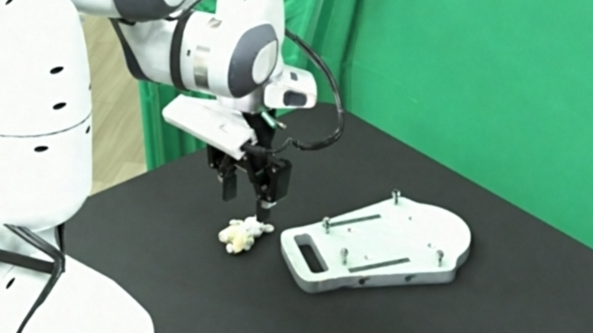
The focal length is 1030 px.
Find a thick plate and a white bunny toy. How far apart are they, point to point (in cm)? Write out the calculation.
Thick plate: pixel (400, 227), depth ≈ 158.1 cm
White bunny toy: pixel (244, 239), depth ≈ 158.8 cm
Offset across the image ≈ 24.0 cm
Depth offset = 158.8 - 158.1 = 0.7 cm
Distance = √(offset across the image² + depth offset²) = √(24.0² + 0.7²) = 24.0 cm
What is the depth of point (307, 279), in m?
1.488
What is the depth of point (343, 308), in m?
1.458
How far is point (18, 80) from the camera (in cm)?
80.8
